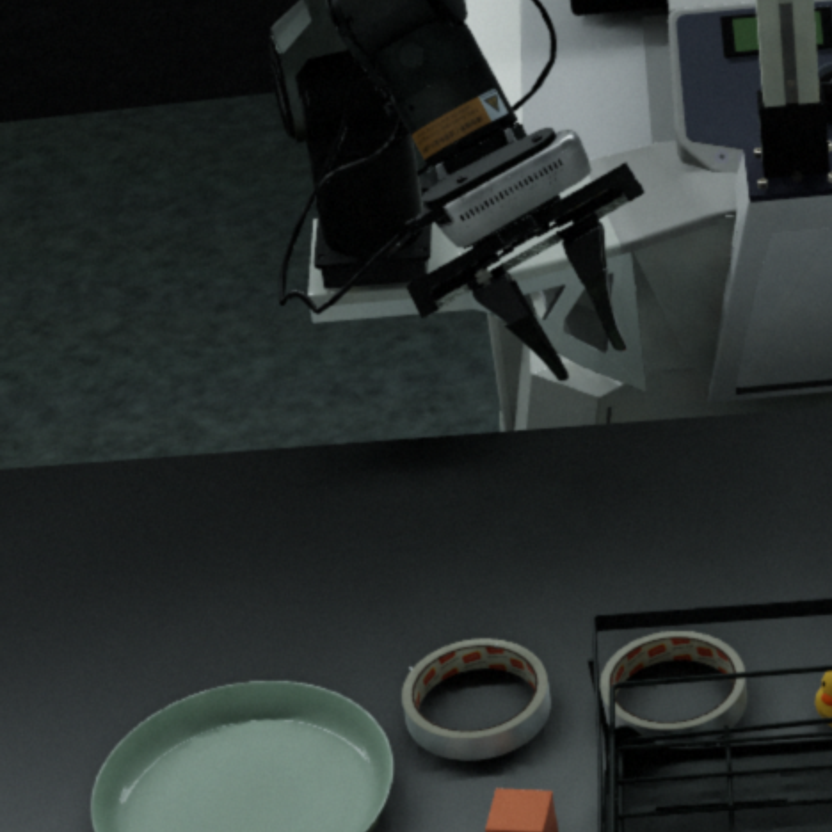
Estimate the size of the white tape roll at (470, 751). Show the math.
True size ≈ 9.1 cm
Edge pixels: (403, 709), (549, 689)
Size in pixels = √((549 - 403)² + (709 - 689)²) = 147 px
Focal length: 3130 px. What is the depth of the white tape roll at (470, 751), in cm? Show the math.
Distance = focal length · true size / size in pixels = 3130 · 9.1 / 147 = 193.8 cm
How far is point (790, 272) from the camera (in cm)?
227.5
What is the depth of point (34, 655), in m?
2.040
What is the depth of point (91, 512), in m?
2.153
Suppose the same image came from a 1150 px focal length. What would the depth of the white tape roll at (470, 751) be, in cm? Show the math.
Distance = focal length · true size / size in pixels = 1150 · 9.1 / 147 = 71.2 cm
